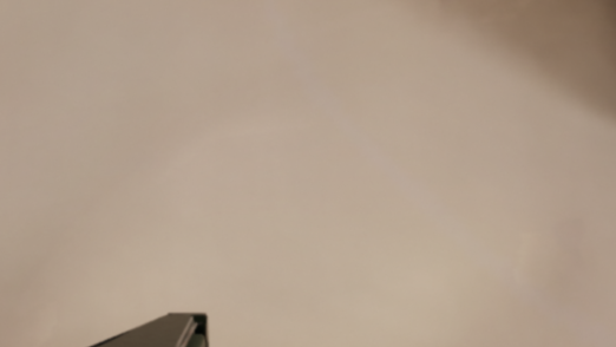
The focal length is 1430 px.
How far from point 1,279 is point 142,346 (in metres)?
0.15

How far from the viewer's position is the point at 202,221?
25.9cm

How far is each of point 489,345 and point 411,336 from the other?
13 millimetres

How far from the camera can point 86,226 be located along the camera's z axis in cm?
26.1

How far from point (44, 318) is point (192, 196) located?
0.04m

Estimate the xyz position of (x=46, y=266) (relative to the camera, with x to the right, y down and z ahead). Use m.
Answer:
(-0.047, 0.017, 0.255)

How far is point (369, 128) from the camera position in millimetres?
274

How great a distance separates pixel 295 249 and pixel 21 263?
5.0 cm

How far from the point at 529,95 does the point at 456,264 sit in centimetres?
4.6

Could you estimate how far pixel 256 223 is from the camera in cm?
25.8

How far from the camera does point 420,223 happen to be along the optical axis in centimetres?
25.4

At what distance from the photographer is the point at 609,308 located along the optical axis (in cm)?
23.6

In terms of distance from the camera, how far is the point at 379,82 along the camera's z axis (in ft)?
0.93

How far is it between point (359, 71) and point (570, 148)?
47 millimetres

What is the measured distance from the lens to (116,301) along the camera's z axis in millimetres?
247

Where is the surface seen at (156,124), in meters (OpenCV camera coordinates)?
(-0.030, -0.010, 0.280)

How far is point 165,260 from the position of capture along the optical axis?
25.3cm

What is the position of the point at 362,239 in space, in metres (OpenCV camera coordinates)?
(0.010, 0.012, 0.253)
